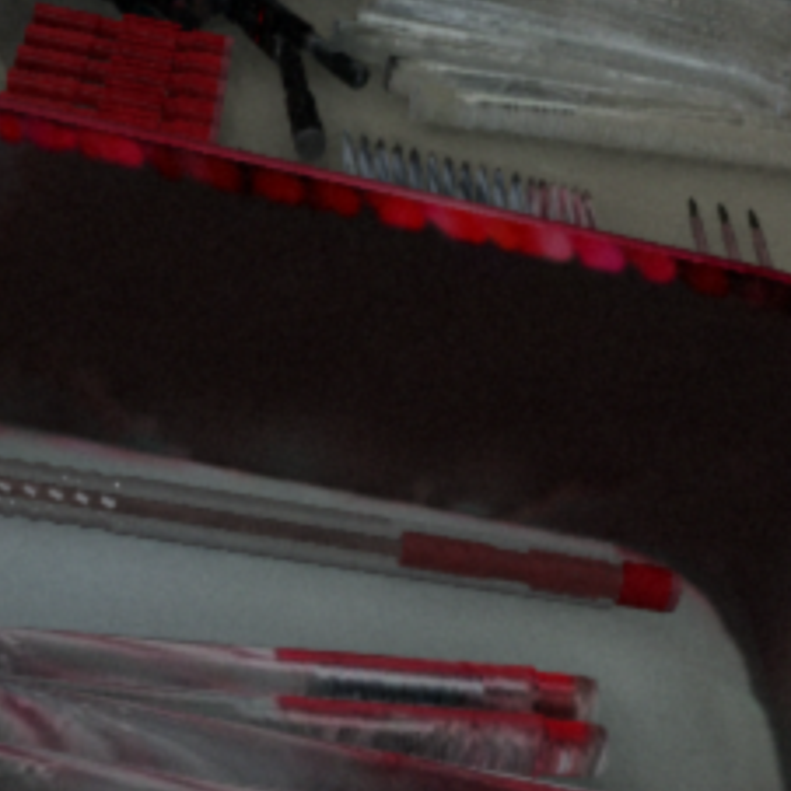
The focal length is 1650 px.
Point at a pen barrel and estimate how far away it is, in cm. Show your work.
Pixel: (691, 78)
Endpoints: (357, 10), (790, 105)
Size in the image = √((790 - 357)² + (105 - 10)²) = 443 px
Actual size ≈ 12.6 cm
Depth = focal length × actual size / size in the image = 1650 × 12.6 / 443 = 46.9 cm
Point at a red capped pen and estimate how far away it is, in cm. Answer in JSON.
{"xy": [89, 491], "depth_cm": 25.9}
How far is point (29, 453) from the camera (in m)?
0.28
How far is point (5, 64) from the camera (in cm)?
38.1
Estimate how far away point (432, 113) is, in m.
0.41
